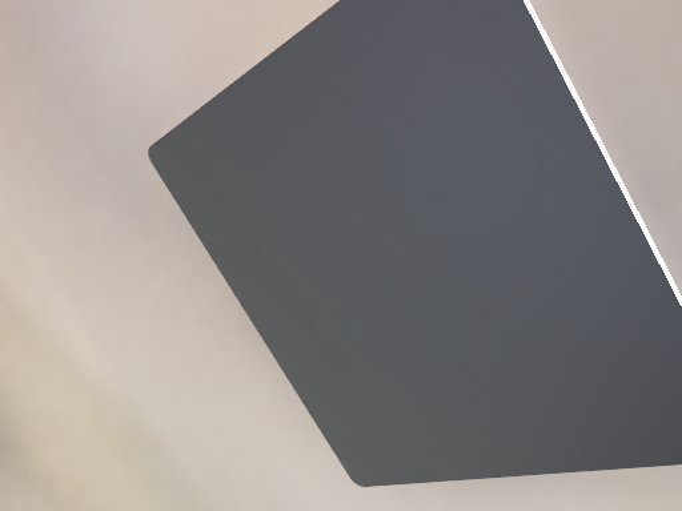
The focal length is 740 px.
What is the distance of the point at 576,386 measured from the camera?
0.155 metres

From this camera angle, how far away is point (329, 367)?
199 mm

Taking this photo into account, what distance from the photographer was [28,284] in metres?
0.280

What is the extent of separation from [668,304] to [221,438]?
16.3cm

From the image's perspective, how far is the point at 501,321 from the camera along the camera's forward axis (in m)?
0.158

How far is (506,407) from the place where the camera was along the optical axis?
169mm

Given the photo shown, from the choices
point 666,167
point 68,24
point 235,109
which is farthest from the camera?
point 68,24

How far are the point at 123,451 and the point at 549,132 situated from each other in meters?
0.235

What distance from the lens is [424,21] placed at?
13.6cm

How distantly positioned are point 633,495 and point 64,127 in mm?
180

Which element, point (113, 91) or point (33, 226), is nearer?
point (113, 91)

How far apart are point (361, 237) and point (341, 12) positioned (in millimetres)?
50

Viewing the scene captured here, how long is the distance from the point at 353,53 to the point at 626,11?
0.172 feet

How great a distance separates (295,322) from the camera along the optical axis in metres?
0.198

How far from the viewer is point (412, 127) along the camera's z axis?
14.8 centimetres

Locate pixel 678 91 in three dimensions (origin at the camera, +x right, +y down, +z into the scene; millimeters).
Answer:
(54, -26, 119)

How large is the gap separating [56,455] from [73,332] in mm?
100

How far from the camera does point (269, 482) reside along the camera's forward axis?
248 mm

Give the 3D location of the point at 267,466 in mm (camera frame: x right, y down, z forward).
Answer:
(-24, 70, 244)

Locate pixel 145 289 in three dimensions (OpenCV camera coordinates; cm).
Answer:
(-6.2, 1.1, 23.5)

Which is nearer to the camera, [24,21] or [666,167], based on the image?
[666,167]

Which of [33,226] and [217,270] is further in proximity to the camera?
[33,226]

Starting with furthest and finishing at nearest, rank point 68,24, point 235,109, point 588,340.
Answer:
point 68,24
point 235,109
point 588,340
